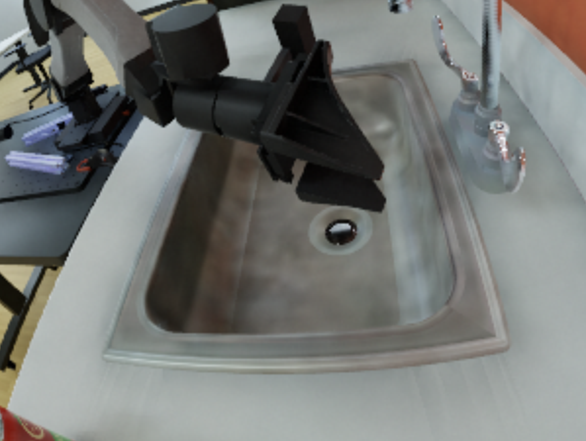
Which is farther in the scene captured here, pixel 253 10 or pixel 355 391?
pixel 253 10

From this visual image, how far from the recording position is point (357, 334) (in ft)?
0.994

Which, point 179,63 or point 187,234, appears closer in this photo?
point 179,63

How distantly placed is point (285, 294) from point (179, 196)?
178 mm

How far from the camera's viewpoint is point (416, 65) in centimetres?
55.6

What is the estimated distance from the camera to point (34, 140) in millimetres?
790

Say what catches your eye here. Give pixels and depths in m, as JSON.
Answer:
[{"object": "faucet handle", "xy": [500, 134], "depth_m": 0.323}]

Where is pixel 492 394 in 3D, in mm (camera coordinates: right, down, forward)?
(144, 132, 244)

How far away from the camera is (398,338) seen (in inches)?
11.49

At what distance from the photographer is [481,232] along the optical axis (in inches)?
13.31

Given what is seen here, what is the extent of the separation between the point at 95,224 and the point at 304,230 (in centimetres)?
28.7

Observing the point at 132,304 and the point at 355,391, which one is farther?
the point at 132,304

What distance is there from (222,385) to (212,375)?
0.52 inches

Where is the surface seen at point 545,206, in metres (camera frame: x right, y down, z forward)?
(0.252, -0.007, 0.336)

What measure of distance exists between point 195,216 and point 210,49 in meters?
0.258

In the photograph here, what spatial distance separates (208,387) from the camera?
0.992ft

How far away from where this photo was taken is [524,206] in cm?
34.4

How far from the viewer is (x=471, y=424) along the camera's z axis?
235 millimetres
